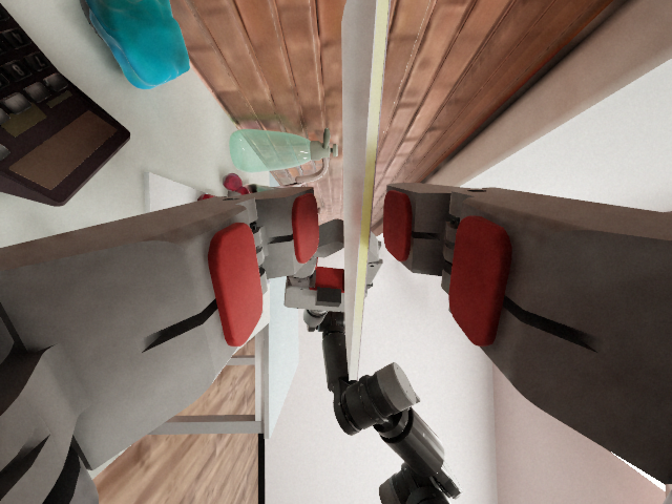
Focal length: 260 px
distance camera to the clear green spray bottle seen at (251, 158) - 25.5 inches
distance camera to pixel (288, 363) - 54.8 inches
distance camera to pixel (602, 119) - 17.9 inches
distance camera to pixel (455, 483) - 20.0 inches
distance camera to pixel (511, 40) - 17.9 inches
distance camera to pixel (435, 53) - 18.8 inches
